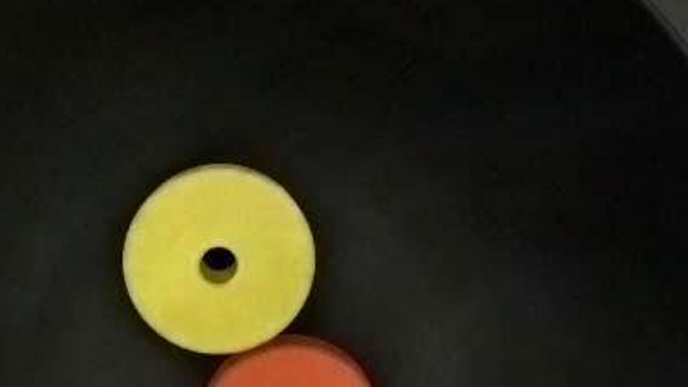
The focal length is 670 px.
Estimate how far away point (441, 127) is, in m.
0.128
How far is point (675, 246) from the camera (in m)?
0.096
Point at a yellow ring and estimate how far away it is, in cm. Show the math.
Location: (189, 213)
Endpoints: (151, 328), (286, 192)
Size in pixels = sqrt((286 - 151)^2 + (328 - 192)^2) = 192 px
Actual size: about 3.7 cm
Depth = focal length * actual size / size in pixels = 670 * 3.7 / 192 = 12.9 cm
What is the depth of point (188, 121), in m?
0.136
